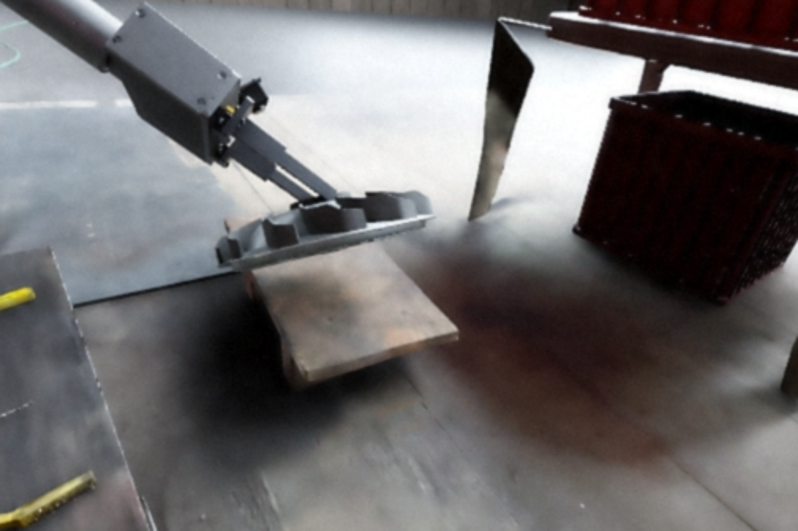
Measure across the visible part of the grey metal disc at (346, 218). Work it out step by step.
Real size ~ 20.3 cm
Endpoints: (215, 251), (429, 198)
Size in pixels = sqrt((429 - 215)**2 + (251 - 198)**2) = 220 px
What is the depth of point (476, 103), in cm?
179.1
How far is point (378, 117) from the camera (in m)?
1.499
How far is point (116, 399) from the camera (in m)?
0.500
